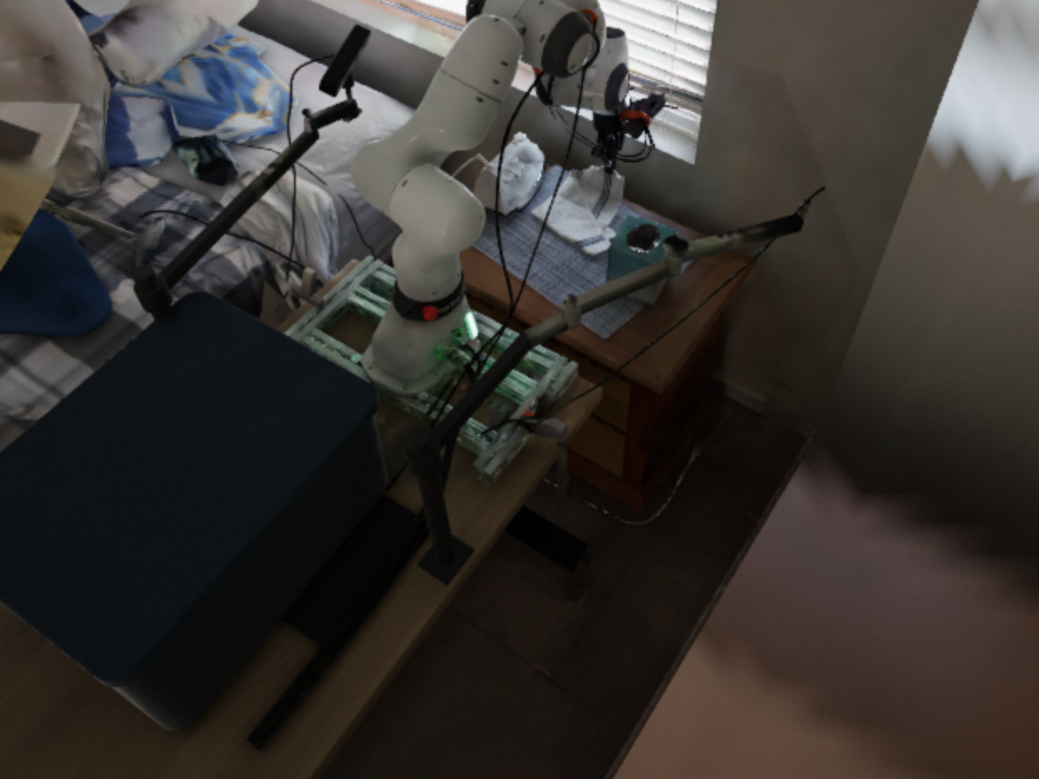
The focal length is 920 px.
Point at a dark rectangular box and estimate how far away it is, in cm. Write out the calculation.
Pixel: (219, 432)
Edges: (66, 396), (303, 589)
Size in pixels = √((303 - 66)² + (589 - 396)²) = 306 px
True size ≈ 44.4 cm
Depth = focal length × true size / size in pixels = 920 × 44.4 / 306 = 133.5 cm
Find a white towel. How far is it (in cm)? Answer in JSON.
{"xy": [588, 213], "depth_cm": 212.9}
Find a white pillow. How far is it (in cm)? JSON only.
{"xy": [141, 39], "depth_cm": 215.2}
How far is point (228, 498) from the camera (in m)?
1.239
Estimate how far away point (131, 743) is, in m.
1.277
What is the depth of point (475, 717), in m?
1.984
